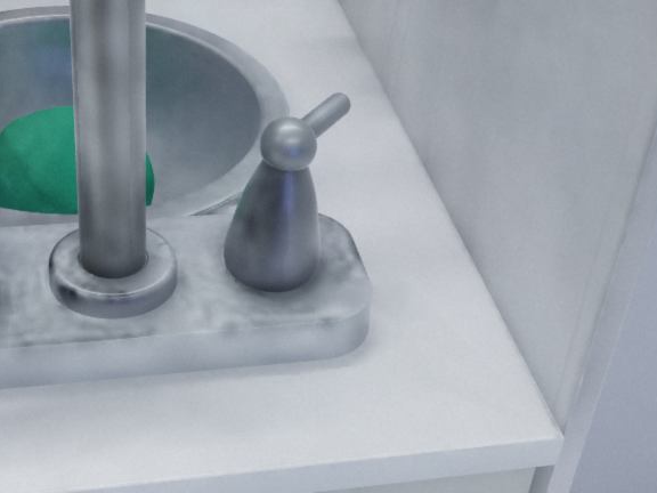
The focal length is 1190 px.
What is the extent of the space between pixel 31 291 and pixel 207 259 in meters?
0.055

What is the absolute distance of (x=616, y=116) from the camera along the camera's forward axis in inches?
12.05

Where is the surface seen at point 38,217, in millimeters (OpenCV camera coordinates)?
(-98, -10, 402)

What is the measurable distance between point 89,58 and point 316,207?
0.086m

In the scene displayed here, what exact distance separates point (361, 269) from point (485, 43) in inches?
3.32

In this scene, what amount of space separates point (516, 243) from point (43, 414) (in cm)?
15.3

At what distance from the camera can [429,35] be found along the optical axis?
0.441m

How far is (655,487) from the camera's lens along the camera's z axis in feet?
1.313

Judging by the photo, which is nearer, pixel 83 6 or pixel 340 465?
pixel 83 6

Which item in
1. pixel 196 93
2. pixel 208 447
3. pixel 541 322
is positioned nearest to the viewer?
pixel 208 447

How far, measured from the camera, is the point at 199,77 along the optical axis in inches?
20.35

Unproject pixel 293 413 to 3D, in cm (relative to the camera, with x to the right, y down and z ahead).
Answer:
(-1.0, 4.8, 34.6)

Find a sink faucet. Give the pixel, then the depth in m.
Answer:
(106, 56), 0.308 m

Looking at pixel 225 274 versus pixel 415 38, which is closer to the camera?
pixel 225 274

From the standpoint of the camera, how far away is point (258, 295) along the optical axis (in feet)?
1.196

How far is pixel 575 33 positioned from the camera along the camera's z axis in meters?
0.325

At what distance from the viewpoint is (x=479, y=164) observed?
0.401m

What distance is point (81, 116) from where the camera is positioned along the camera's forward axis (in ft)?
1.055

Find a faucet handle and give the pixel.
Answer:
(288,250)
